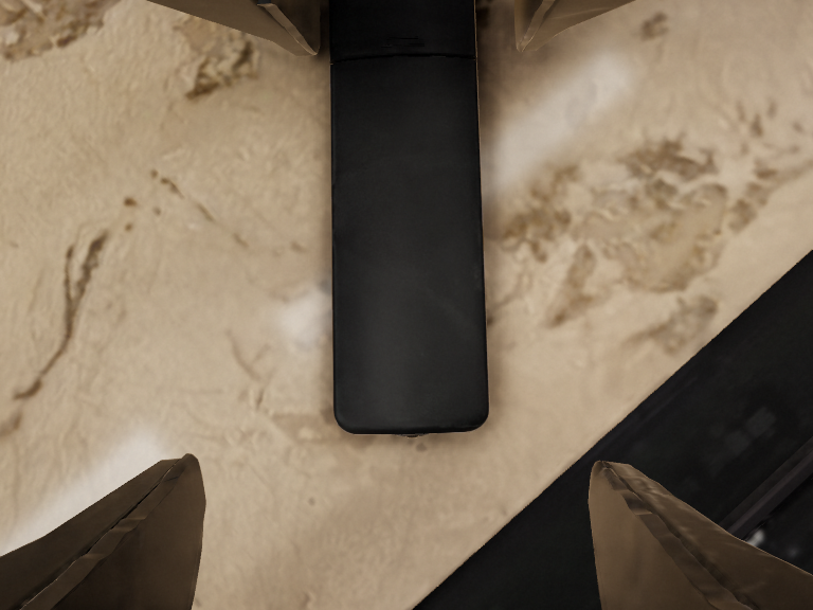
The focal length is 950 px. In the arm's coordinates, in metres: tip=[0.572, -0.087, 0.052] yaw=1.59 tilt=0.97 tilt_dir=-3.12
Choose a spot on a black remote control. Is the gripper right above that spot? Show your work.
Black remote control: pixel (412, 184)
Spot straight below the gripper: (399, 459)
Offset right in the image ≈ 0.004 m
Offset up in the image ≈ 0.067 m
Image right, in the arm's axes = (cos(yaw), sin(yaw)) = (cos(1.59), sin(1.59)) = (-0.019, 1.000)
Image up, in the arm's axes = (-sin(yaw), cos(yaw)) = (-1.000, -0.019)
Move = offset right * image right + offset up * image up = 0.004 * (-0.019, 1.000) + 0.067 * (-1.000, -0.019) = (-0.067, 0.003) m
Target = tip + move = (0.572, -0.087) + (-0.067, 0.003) = (0.505, -0.084) m
Length of the move = sqrt((-0.067)^2 + 0.003^2) = 0.067 m
Lined up (within 0.02 m)? 0.067 >= 0.02, so no
